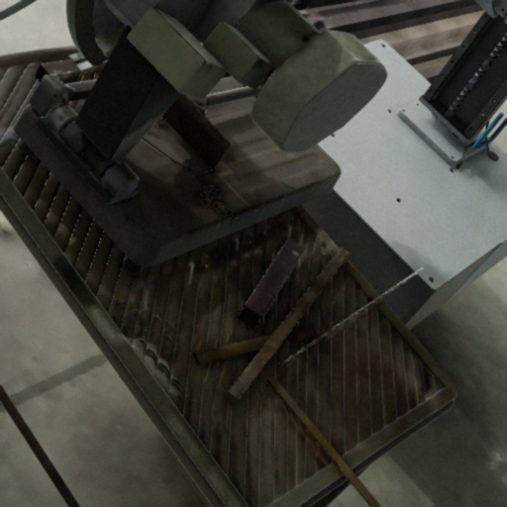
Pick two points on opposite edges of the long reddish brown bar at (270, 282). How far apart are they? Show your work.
Real size ≈ 2.8 cm
Endpoints: (262, 277), (280, 289)
Apparent size = √((280 − 262)² + (289 − 277)²) = 22 px
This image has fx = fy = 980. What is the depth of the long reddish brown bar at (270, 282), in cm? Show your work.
Depth = focal length × real size / apparent size = 980 × 2.8 / 22 = 124.7 cm
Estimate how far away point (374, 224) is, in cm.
181.1
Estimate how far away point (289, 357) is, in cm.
126.5
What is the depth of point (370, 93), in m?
1.190
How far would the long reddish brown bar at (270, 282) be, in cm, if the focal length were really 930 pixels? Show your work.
Depth = focal length × real size / apparent size = 930 × 2.8 / 22 = 118.4 cm
